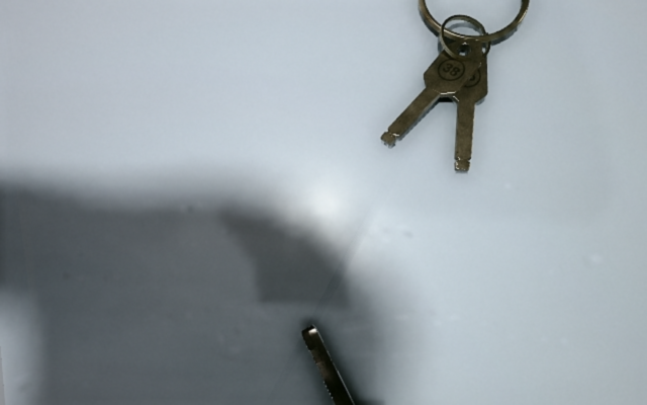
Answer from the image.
Input: distance the keys at (452, 66) and the point at (467, 146)
I need it in cm. Round it. Spell it out.
Output: Three centimetres.
Input: The keys at (452, 66) — depth, in cm? Round it. Spell it out.
Output: Thirteen centimetres.
Input: What is the distance between the camera and the point at (467, 291), in cm? Round it. Spell it out.
Output: Twelve centimetres.
Input: please estimate depth for the point at (268, 83)
I need it in cm. Round it. Spell it out.
Output: Fourteen centimetres.
Input: Determine the distance from the point at (201, 369) to the point at (467, 291). I need it in cm. Round it. Spell it out.
Output: Nine centimetres.
Input: Find the depth of the point at (235, 136). I need it in cm. Round it. Spell it out.
Output: Fourteen centimetres.
